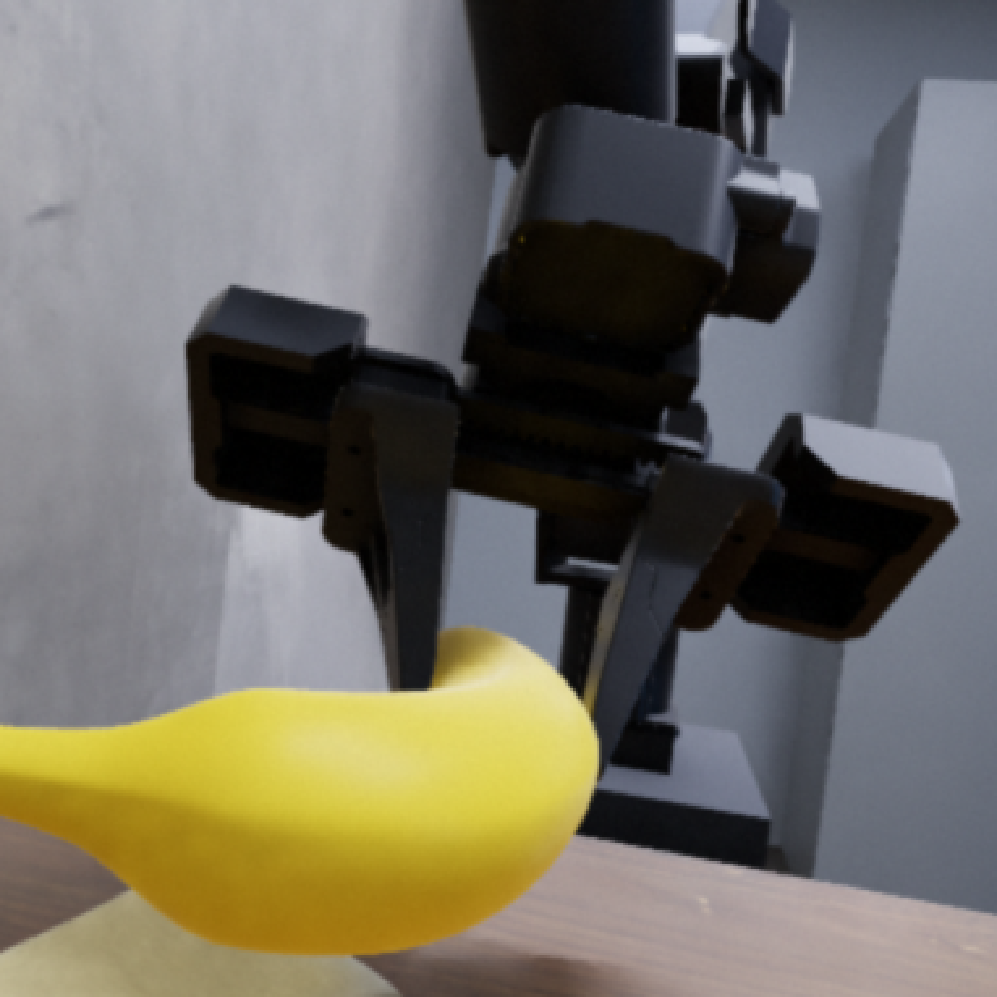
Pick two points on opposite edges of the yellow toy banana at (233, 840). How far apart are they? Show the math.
Real size: about 3.3 cm
Edge pixels: (220, 696), (244, 949)
Size in the image = sqrt((244 - 220)^2 + (949 - 696)^2) = 254 px
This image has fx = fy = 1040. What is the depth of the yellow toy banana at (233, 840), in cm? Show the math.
Distance from the camera = focal length * real size / size in the image = 1040 * 3.3 / 254 = 13.5 cm
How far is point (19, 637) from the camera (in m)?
0.886
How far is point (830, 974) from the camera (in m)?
0.308
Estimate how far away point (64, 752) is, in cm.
13.9
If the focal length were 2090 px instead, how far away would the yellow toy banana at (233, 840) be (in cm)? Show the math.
Distance from the camera = focal length * real size / size in the image = 2090 * 3.3 / 254 = 27.2 cm
